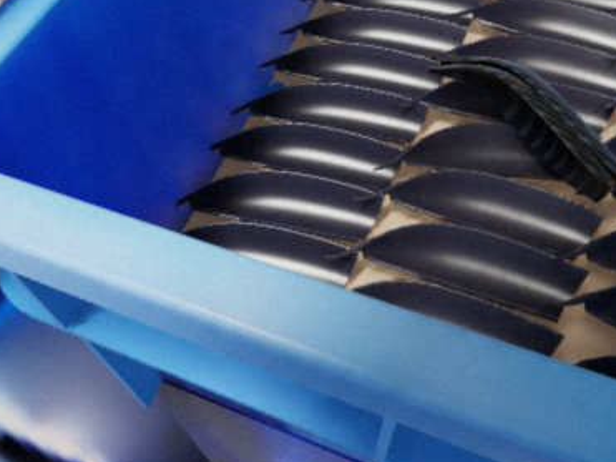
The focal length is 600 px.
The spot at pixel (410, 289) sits 29 cm from the camera.
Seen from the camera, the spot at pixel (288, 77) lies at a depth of 39 cm.
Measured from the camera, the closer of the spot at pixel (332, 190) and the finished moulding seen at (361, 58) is the spot at pixel (332, 190).
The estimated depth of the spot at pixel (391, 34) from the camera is 40 cm.
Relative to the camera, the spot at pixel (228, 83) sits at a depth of 33 cm.
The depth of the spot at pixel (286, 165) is 34 cm.
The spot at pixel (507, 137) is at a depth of 34 cm.
